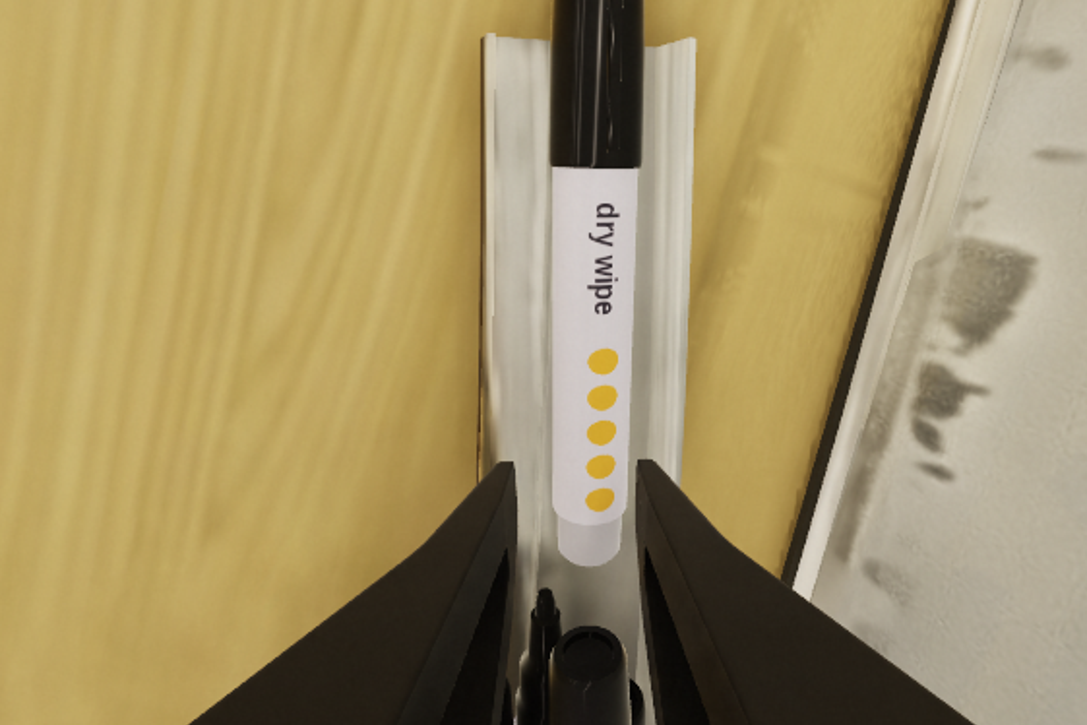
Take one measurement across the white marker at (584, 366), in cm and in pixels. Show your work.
True size ≈ 1.6 cm
Edges: (552, 366), (631, 366)
Size in the image = 631 − 552 = 79 px
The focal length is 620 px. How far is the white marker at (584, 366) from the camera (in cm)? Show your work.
Depth = focal length × true size ÷ size in the image = 620 × 1.6 ÷ 79 = 12.6 cm
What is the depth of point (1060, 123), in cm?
12.7
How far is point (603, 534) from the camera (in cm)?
13.5
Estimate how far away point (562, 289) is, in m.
0.122
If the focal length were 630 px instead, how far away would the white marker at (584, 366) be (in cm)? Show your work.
Depth = focal length × true size ÷ size in the image = 630 × 1.6 ÷ 79 = 12.8 cm
